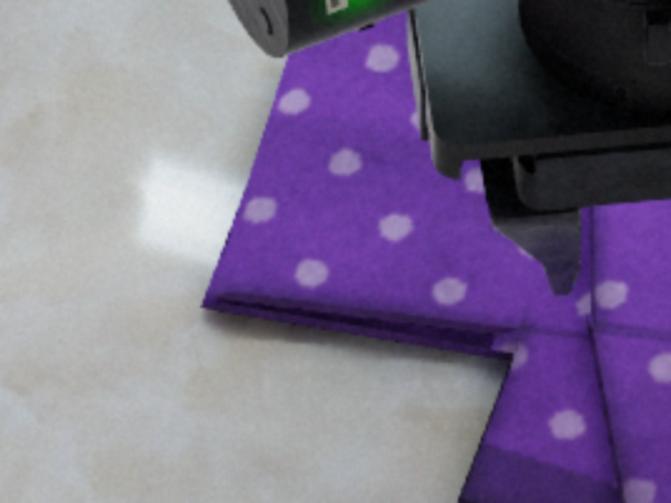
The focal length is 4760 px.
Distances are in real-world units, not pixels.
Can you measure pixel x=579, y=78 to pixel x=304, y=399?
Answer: Roughly 18.2 cm
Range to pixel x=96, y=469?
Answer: Roughly 118.2 cm
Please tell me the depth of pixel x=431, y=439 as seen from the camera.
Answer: Roughly 117.7 cm
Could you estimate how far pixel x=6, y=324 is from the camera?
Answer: Roughly 121.3 cm
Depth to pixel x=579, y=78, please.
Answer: Roughly 103.4 cm
